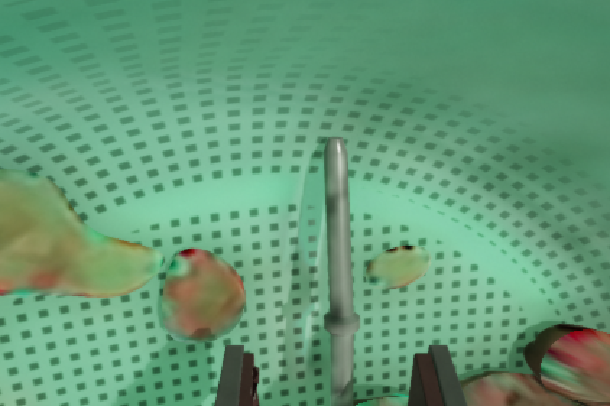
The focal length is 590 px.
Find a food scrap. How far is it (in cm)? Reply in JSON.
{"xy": [596, 379], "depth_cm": 13.6}
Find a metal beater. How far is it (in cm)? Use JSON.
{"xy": [334, 324], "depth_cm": 12.2}
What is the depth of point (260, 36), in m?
0.08
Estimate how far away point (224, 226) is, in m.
0.13
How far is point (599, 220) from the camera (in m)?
0.13
